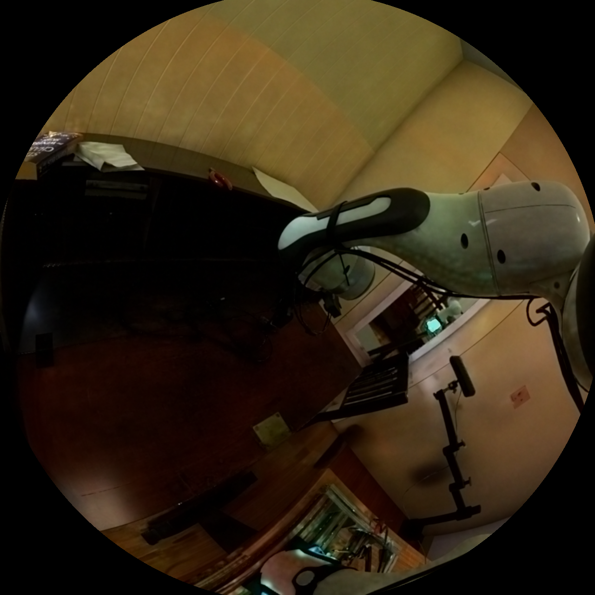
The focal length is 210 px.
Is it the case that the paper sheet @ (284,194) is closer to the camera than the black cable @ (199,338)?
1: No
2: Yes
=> 1: No
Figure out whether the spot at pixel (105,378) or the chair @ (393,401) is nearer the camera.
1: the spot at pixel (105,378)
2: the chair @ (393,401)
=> 1: the spot at pixel (105,378)
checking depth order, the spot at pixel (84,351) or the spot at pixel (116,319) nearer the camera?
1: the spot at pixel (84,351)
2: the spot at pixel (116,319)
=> 1: the spot at pixel (84,351)
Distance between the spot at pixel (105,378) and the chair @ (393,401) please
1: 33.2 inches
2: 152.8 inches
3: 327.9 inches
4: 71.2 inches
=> 1: 33.2 inches
